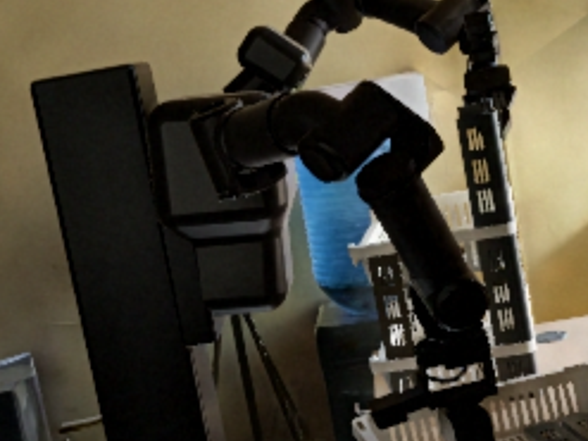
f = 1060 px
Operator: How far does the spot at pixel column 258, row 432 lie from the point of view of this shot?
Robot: 2.63 meters
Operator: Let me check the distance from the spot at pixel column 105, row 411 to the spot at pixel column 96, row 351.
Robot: 0.11 meters
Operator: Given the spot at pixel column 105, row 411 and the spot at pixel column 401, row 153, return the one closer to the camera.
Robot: The spot at pixel column 401, row 153
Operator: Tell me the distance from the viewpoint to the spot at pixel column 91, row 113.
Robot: 1.74 meters
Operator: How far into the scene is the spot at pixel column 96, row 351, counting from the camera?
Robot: 1.81 meters
